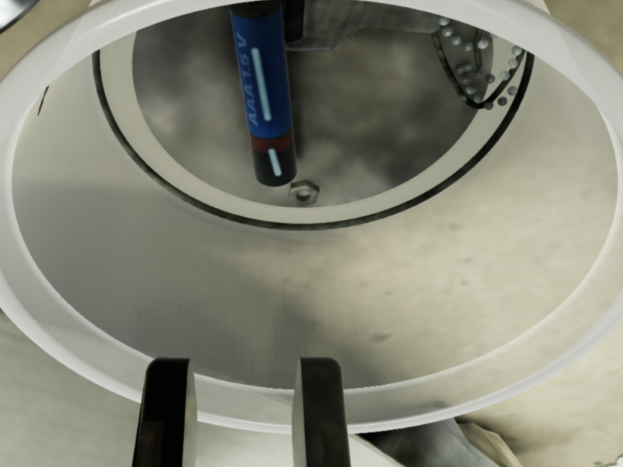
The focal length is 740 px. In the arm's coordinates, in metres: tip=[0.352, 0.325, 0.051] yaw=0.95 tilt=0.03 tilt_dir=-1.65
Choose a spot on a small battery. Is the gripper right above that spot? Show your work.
Small battery: at (265, 101)
Spot straight below the gripper: (248, 124)
Error right in the picture ≈ 0.004 m
Error up in the picture ≈ 0.009 m
Picture right, in the arm's axes = (cos(yaw), sin(yaw)) = (cos(0.95), sin(0.95)) = (0.582, 0.813)
Picture up, in the arm's axes = (-sin(yaw), cos(yaw)) = (-0.813, 0.582)
Move = error right × picture right + error up × picture up = 0.004 × (0.582, 0.813) + 0.009 × (-0.813, 0.582) = (-0.005, 0.008) m
Goal = tip + move = (0.352, 0.325) + (-0.005, 0.008) = (0.347, 0.333) m
Length of the move = √((-0.005)² + 0.008²) = 0.009 m
Lined up (within 0.02 m)? 0.009 < 0.02, so yes
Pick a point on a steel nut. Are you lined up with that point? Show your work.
Steel nut: at (305, 183)
Spot straight below the gripper: (248, 124)
Error right in the picture ≈ 0.015 m
Error up in the picture ≈ -0.024 m
Picture right, in the arm's axes = (cos(yaw), sin(yaw)) = (cos(0.95), sin(0.95)) = (0.582, 0.813)
Picture up, in the arm's axes = (-sin(yaw), cos(yaw)) = (-0.813, 0.582)
Move = error right × picture right + error up × picture up = 0.015 × (0.582, 0.813) + (-0.024) × (-0.813, 0.582) = (0.028, -0.002) m
Goal = tip + move = (0.352, 0.325) + (0.028, -0.002) = (0.380, 0.323) m
Length of the move = √(0.028² + (-0.002)²) = 0.028 m
Lined up (within 0.02 m)? 0.028 ≥ 0.02, so no
